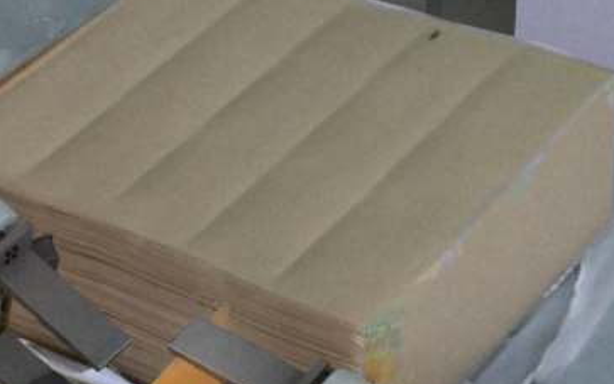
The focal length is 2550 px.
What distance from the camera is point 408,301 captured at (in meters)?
1.90

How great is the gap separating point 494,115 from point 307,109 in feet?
0.50

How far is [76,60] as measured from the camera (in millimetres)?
2138

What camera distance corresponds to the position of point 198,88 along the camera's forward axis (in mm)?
2105

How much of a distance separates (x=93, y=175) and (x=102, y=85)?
0.13m

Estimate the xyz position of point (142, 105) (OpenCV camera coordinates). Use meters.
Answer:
(-0.134, -0.070, 2.084)

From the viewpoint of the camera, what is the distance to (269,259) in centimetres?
191.6

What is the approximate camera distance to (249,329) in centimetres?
191.6

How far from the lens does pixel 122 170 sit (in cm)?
200.9

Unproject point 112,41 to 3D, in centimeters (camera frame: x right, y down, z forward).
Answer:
(-16.5, -12.8, 216.2)

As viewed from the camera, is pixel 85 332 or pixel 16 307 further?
pixel 16 307

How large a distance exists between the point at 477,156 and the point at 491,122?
48 millimetres

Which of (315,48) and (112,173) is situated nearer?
(112,173)

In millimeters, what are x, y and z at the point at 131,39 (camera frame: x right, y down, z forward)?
(-149, -129, 2165)

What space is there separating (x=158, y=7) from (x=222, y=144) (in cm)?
21.8

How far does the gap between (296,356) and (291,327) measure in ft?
0.08

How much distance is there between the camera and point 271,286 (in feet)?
6.20

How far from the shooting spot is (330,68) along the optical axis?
2129 mm

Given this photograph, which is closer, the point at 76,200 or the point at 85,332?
the point at 85,332

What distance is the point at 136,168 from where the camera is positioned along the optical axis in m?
2.01

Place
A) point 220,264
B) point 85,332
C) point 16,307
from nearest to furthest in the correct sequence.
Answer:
point 85,332 → point 220,264 → point 16,307

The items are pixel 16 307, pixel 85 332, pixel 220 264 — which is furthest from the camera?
pixel 16 307

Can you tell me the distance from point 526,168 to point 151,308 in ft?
1.04
